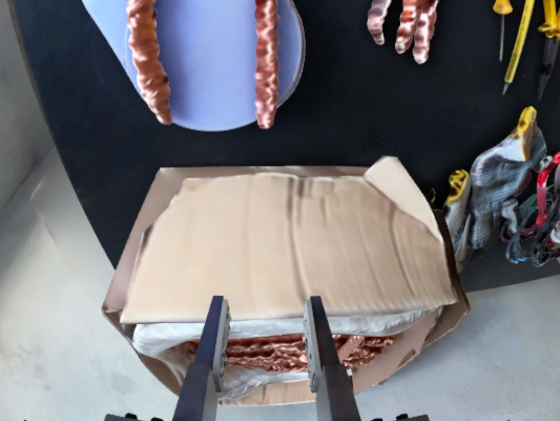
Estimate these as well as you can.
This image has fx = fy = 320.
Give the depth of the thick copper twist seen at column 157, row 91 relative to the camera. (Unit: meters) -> In camera coordinates, the thick copper twist seen at column 157, row 91 has a depth of 0.208m.
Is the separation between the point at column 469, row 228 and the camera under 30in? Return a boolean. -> true
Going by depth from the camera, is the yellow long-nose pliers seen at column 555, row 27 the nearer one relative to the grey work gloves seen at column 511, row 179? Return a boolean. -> true
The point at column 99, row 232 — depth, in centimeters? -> The camera sees the point at column 99, row 232 at a depth of 39.5cm.
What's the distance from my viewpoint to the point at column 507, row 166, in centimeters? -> The camera sees the point at column 507, row 166 at a depth of 32.5cm.
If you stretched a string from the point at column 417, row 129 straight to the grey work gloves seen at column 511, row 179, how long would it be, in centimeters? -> The distance of the point at column 417, row 129 from the grey work gloves seen at column 511, row 179 is about 16.5cm.
